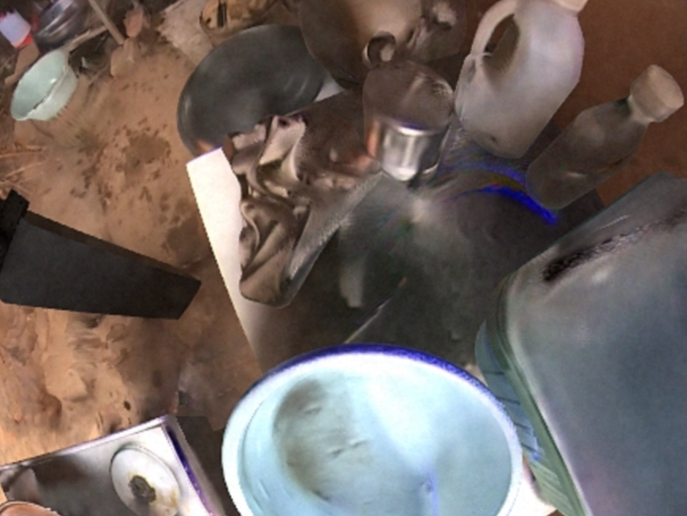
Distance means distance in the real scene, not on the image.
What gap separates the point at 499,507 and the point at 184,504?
36.6 cm

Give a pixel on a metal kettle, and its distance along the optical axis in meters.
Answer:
[421,29], 0.395 meters

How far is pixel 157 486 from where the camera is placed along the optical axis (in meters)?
0.35

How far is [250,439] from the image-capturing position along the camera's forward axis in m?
0.28

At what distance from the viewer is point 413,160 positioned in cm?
33.8

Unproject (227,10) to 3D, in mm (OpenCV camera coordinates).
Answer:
(-439, -903, 1089)

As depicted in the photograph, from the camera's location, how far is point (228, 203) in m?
0.41

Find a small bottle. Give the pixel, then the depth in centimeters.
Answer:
(659,97), 17.2 centimeters

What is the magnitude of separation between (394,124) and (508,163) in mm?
192

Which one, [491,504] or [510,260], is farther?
[510,260]

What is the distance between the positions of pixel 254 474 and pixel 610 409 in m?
0.28

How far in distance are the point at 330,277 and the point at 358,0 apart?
34.2 centimetres

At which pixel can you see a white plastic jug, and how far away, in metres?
(516, 73), 0.284 metres

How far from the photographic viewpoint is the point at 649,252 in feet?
0.51

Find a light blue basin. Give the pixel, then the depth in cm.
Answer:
[309,437], 35.4 cm

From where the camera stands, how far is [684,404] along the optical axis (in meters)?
0.14

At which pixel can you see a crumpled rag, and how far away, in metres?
[328,170], 0.376 metres

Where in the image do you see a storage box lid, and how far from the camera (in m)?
(665, 423), 0.145 m

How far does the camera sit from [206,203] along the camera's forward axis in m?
0.41

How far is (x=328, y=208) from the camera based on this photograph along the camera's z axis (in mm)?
360

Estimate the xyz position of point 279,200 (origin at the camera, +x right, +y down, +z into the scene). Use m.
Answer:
(-0.066, -0.059, 0.370)

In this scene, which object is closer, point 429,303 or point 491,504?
point 491,504

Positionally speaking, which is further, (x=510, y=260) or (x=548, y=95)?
(x=510, y=260)
